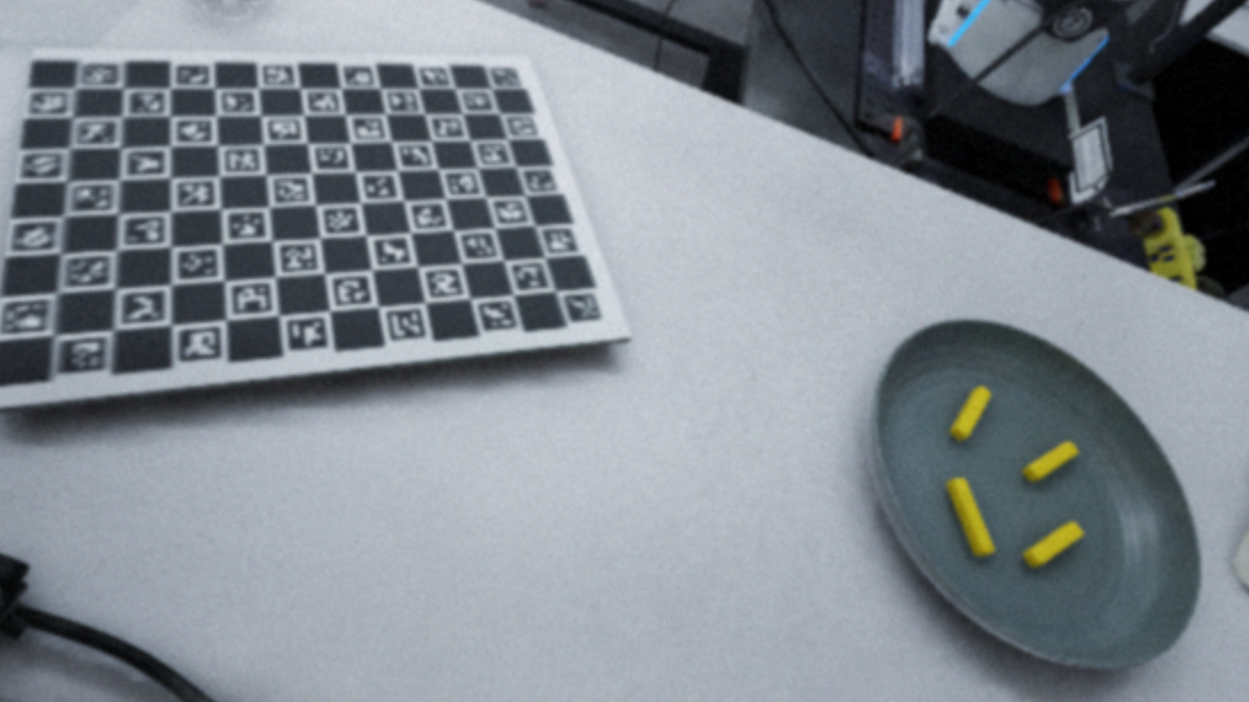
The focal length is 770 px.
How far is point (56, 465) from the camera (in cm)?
42.9
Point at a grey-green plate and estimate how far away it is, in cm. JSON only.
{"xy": [1138, 545], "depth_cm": 56.3}
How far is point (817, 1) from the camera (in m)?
1.019
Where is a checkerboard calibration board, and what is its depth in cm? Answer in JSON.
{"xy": [470, 209], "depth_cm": 56.5}
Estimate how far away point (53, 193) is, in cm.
49.5
